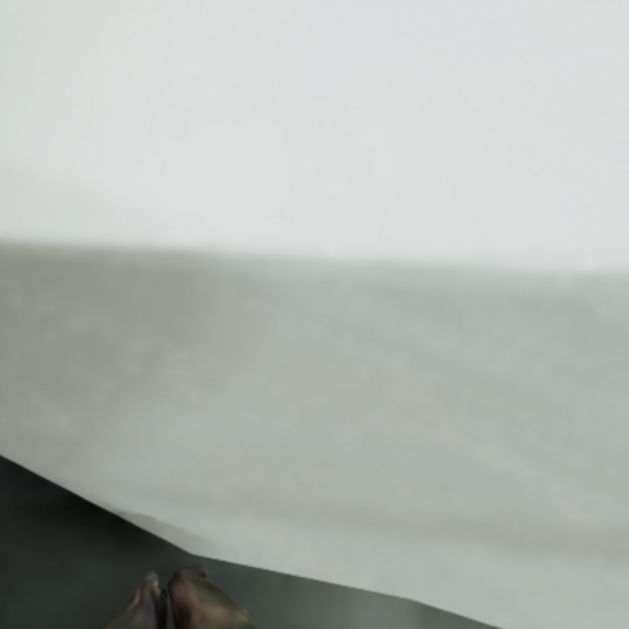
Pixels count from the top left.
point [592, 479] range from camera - 4 centimeters
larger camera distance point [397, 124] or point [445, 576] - point [445, 576]
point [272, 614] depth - 14 centimeters
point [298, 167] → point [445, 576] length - 5 centimeters
